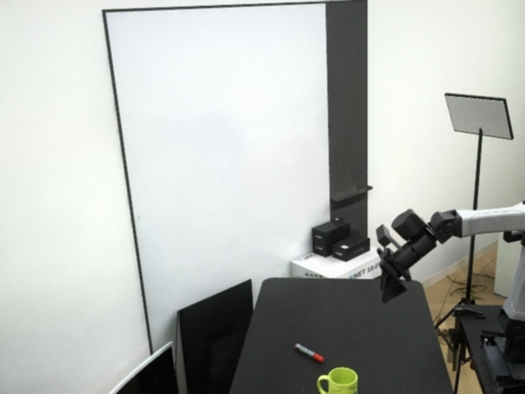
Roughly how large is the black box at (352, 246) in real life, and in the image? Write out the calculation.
True span ≈ 22.9 cm
Opposite edges: (332, 256), (369, 239)
Span in pixels = √((369 - 332)² + (256 - 239)²) = 41 px
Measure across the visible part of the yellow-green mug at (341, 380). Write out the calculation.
True span ≈ 12.5 cm
Opposite edges: (317, 380), (357, 380)
Span in pixels = 357 - 317 = 40 px
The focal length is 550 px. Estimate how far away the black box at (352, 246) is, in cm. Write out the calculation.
Distance from the camera = focal length · true span / span in pixels = 550 · 22.9 / 41 = 307.2 cm
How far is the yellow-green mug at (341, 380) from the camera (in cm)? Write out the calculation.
Distance from the camera = focal length · true span / span in pixels = 550 · 12.5 / 40 = 171.9 cm
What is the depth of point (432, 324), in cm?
204.3
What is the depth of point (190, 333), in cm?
256.1
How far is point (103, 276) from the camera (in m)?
2.24
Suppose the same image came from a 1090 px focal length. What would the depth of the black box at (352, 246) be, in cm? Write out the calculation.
Distance from the camera = focal length · true span / span in pixels = 1090 · 22.9 / 41 = 608.8 cm
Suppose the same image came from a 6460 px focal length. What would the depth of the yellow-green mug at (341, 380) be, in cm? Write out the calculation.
Distance from the camera = focal length · true span / span in pixels = 6460 · 12.5 / 40 = 2018.8 cm
